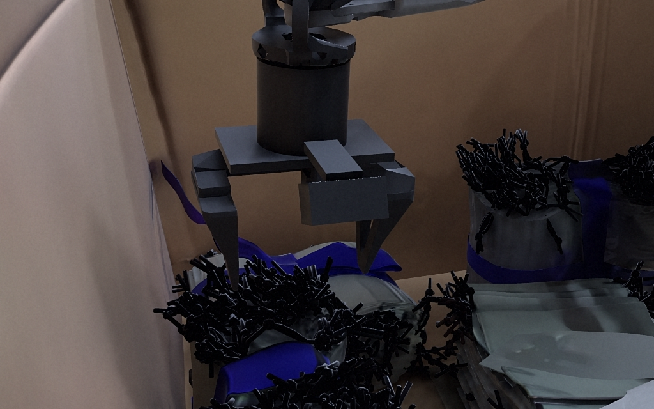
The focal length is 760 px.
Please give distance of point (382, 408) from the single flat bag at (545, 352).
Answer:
24.7 centimetres
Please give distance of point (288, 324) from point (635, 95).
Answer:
63.3 centimetres
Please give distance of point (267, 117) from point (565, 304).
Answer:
42.9 centimetres
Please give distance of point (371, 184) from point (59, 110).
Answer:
23.3 centimetres
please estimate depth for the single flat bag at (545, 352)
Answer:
68.3 centimetres
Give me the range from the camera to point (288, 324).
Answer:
59.2 centimetres
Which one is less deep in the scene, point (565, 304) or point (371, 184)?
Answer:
point (371, 184)
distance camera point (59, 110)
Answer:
50.4 centimetres
